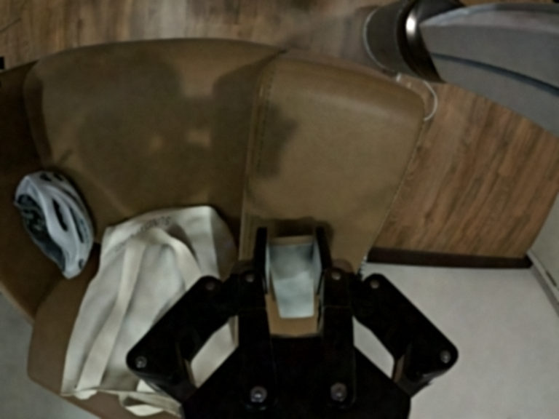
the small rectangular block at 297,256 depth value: 6.0 in
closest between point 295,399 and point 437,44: point 295,399
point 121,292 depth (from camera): 12.1 in
